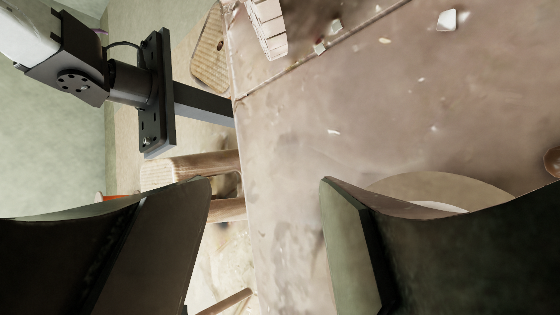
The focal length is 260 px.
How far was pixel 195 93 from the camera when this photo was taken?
1.581 ft

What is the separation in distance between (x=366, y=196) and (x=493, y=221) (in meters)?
0.044

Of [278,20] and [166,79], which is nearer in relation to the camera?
[278,20]

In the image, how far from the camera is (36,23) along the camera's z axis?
0.905 ft

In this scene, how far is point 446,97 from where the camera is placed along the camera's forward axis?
0.592 feet

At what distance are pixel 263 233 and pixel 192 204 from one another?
185mm

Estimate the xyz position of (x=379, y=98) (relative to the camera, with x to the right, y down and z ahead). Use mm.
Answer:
(79, -47, 209)

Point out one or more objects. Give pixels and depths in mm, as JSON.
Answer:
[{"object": "brown rod", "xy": [216, 309], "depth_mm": 1164}, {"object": "slotted disc", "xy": [267, 27], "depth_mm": 195}, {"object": "small white scrap", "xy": [444, 20], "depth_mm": 183}]

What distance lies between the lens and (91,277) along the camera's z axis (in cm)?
5.2

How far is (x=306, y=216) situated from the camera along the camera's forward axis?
24.2 centimetres

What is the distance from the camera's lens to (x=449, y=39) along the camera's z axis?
0.182m

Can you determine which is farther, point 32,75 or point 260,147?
point 32,75

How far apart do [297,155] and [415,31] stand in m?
0.138

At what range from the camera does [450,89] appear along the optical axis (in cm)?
17.9

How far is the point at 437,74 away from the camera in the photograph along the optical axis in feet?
0.608

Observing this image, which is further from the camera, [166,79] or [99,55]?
[166,79]

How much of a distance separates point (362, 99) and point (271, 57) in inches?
3.44

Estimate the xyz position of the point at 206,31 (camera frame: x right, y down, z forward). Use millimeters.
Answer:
(-229, -394, 815)
